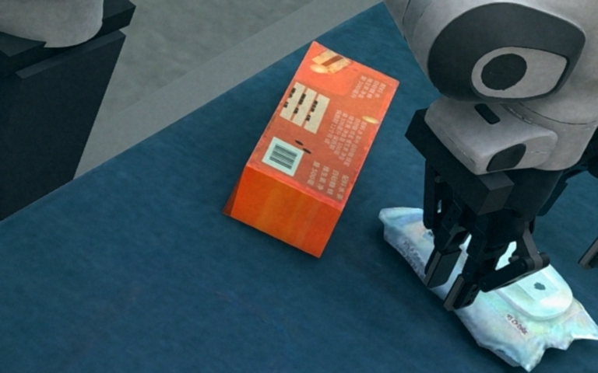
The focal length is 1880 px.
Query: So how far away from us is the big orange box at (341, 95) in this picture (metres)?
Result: 1.66 m
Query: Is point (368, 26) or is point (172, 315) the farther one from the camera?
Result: point (368, 26)
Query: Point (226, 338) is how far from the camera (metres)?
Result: 1.44 m
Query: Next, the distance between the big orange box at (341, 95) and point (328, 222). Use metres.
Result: 0.17 m
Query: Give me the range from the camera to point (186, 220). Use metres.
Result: 1.53 m
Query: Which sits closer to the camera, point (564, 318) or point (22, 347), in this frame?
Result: point (22, 347)
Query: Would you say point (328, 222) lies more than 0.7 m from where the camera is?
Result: yes
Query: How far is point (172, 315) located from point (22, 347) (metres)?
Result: 0.13 m
